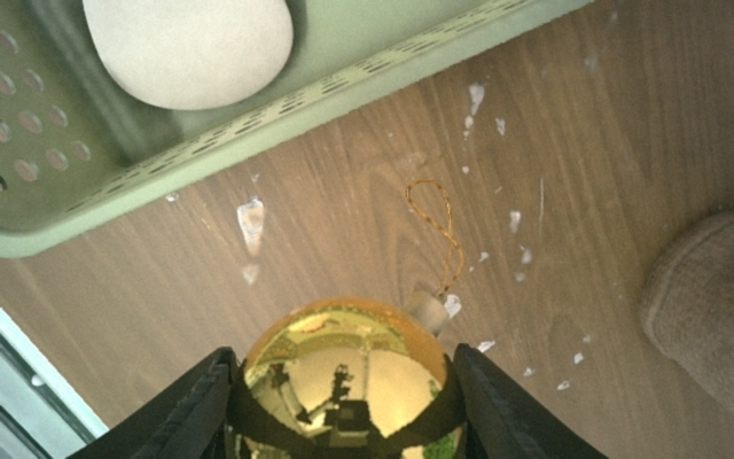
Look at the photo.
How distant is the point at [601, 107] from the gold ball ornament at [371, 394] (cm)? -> Approx. 20.3 centimeters.
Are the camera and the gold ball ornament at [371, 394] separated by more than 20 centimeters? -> Nope.
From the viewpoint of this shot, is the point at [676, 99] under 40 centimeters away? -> Yep.
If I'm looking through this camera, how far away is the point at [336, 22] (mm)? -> Approx. 185 millimeters.
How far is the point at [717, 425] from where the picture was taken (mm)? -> Approx. 296 millimeters.
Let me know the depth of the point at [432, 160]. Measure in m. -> Approx. 0.214 meters.
